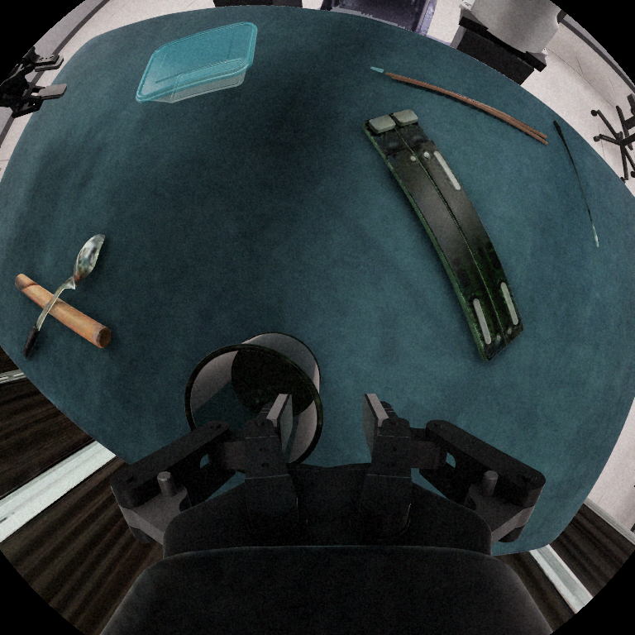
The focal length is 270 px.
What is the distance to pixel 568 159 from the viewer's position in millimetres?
224

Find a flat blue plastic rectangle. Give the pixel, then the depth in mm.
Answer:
(199, 64), 182 mm

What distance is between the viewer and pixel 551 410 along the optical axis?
243 mm

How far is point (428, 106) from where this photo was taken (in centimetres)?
22.8

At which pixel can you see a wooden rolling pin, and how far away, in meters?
(87,327), 0.225 meters

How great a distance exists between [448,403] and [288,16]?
567 mm

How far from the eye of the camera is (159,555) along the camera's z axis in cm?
35.0

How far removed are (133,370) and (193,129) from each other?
0.282m

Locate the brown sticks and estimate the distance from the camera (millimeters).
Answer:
(510, 121), 219 millimeters

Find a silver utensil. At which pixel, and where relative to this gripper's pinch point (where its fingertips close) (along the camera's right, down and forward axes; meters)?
(89, 257), offset (-0.248, -0.118, 0.065)

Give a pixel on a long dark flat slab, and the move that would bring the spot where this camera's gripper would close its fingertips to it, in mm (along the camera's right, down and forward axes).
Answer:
(441, 209), offset (109, -155, 73)

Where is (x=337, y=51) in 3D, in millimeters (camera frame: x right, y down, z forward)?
(26, -338, 226)

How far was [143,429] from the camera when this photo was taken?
25.3cm

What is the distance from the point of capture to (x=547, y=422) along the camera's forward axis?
24.3 centimetres

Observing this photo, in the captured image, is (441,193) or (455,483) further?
(441,193)

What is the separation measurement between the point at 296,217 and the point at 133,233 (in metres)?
0.184

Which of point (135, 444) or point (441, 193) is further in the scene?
point (135, 444)

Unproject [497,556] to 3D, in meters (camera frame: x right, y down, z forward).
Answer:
(0.453, 0.603, 0.380)

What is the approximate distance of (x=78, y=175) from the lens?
0.786ft

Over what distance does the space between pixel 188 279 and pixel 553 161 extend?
0.484 metres

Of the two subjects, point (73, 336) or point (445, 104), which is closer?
point (445, 104)

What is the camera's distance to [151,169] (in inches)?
9.37
